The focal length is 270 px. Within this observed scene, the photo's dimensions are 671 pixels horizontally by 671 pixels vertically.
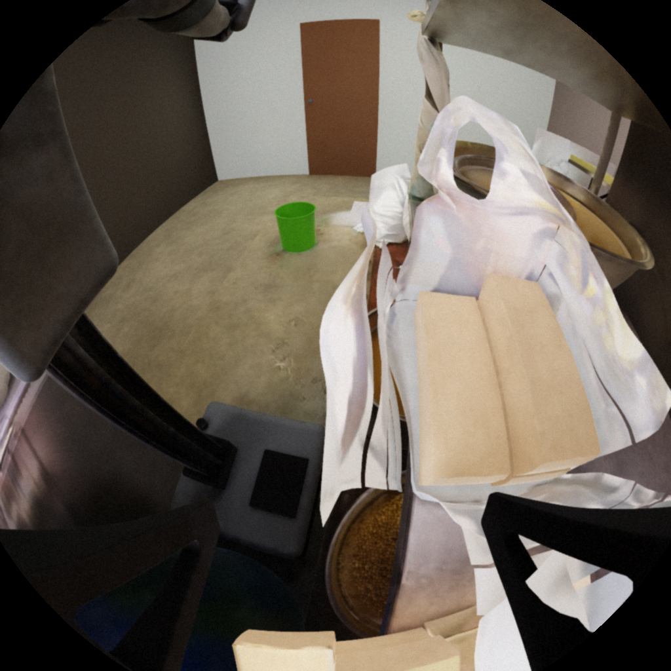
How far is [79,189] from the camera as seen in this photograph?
139 mm

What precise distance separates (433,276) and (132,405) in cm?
51.4

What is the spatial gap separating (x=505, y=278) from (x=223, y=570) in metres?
0.729

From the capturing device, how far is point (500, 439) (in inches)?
7.82

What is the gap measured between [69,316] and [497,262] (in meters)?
0.454

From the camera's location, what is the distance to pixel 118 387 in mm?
332

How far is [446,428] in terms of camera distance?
210 millimetres

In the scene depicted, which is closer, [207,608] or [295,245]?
[207,608]

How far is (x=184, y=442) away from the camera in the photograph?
0.522m

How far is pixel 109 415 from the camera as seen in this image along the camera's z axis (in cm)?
32.3

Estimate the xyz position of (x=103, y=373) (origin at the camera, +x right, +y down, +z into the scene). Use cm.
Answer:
(-34.9, 5.8, 30.1)

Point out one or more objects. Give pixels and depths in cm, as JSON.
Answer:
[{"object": "green bucket", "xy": [294, 222], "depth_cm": 165.1}, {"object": "tofu block", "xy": [536, 442], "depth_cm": 15.7}]

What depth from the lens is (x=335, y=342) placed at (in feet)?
0.646

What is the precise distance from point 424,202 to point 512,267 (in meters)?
0.136

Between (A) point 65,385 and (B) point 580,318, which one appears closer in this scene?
(B) point 580,318

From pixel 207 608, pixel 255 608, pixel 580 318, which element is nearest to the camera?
pixel 580 318

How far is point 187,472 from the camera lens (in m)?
0.673

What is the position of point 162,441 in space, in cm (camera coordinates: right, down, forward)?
(-35.0, 21.5, 44.4)
